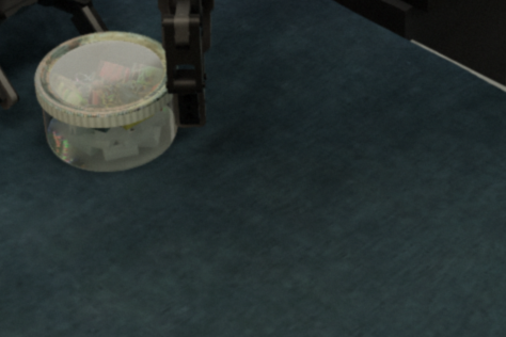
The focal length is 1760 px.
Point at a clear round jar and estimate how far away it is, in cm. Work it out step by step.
Position in the image: (127, 153)
Endpoints: (48, 142), (176, 132)
Size in pixels = sqrt((176 - 48)**2 + (142 - 132)**2) = 128 px
Actual size ~ 9.6 cm
Distance = focal length * actual size / size in pixels = 1760 * 9.6 / 128 = 132.0 cm
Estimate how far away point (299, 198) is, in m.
1.25
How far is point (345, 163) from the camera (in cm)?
127.3
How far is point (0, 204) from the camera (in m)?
1.27
